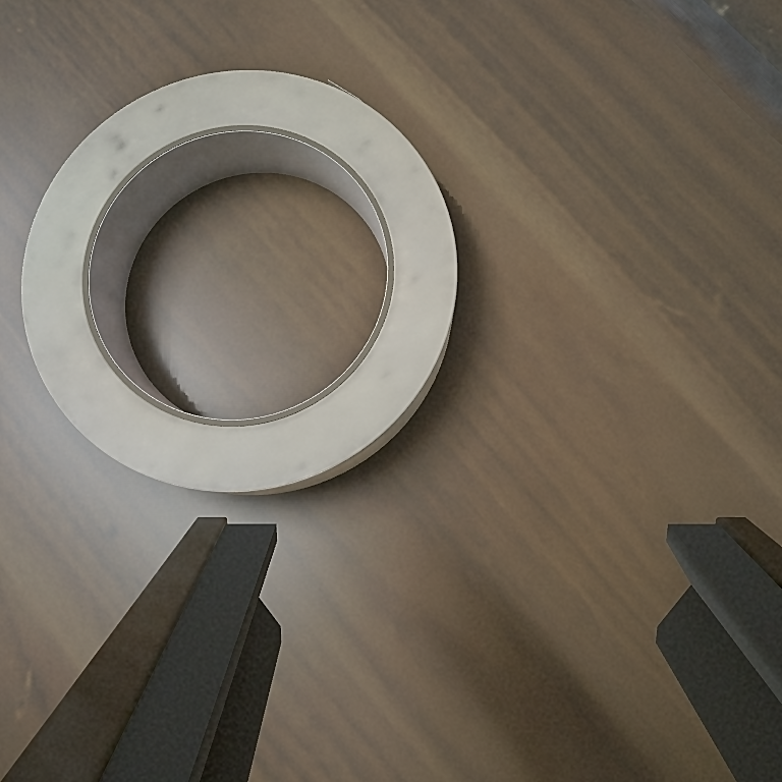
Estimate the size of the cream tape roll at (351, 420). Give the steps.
Real size: about 11.3 cm
Edges: (24, 254), (453, 308)
Size in the image = sqrt((453 - 24)^2 + (308 - 254)^2) = 432 px
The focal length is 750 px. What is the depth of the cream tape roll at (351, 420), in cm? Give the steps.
Distance = focal length * real size / size in the image = 750 * 11.3 / 432 = 19.6 cm
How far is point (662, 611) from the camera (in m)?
0.20
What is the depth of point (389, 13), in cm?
23.3
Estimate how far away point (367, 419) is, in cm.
18.7
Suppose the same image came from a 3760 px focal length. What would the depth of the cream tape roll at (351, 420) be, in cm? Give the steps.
Distance = focal length * real size / size in the image = 3760 * 11.3 / 432 = 98.4 cm
